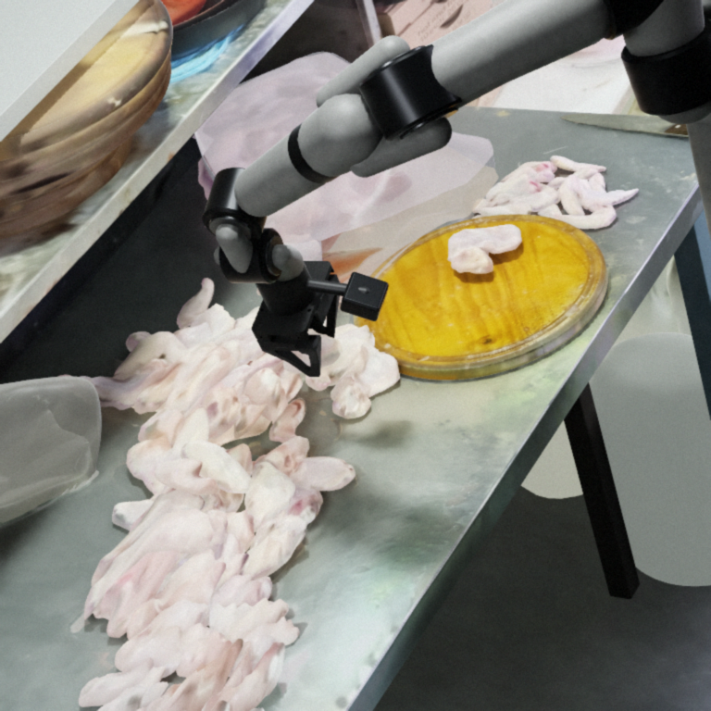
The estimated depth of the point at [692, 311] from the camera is 3.39 m.
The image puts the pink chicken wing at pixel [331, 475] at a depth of 2.86 m.
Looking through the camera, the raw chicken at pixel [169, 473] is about 2.80 m away.
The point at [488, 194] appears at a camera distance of 3.22 m.
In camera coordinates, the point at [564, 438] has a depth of 4.07 m.
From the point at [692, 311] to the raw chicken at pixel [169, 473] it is 0.88 m.
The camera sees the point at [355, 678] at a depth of 2.62 m.
